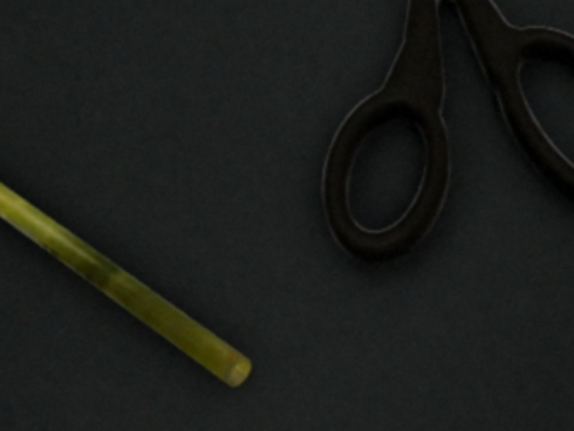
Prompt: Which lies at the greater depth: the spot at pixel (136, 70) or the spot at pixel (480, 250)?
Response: the spot at pixel (136, 70)

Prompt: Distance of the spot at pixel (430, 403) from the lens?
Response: approx. 0.241 m

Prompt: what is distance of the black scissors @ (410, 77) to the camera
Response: approx. 0.270 m

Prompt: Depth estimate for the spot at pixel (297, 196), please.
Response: approx. 0.273 m

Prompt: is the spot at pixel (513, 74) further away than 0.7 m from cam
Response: no

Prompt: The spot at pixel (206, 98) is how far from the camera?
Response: approx. 0.293 m

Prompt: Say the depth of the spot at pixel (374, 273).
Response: approx. 0.258 m

